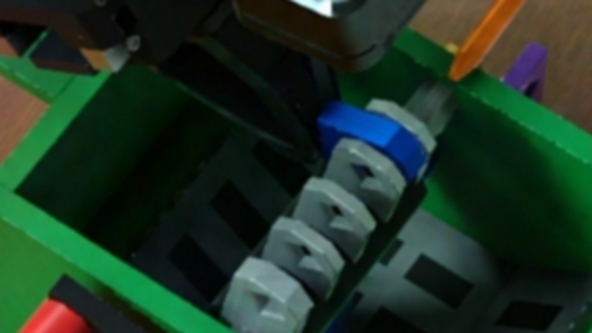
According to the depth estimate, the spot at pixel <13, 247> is 96 centimetres from the camera.
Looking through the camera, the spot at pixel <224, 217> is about 103 centimetres away.
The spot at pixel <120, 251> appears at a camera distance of 101 centimetres.
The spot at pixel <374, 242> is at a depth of 95 centimetres.
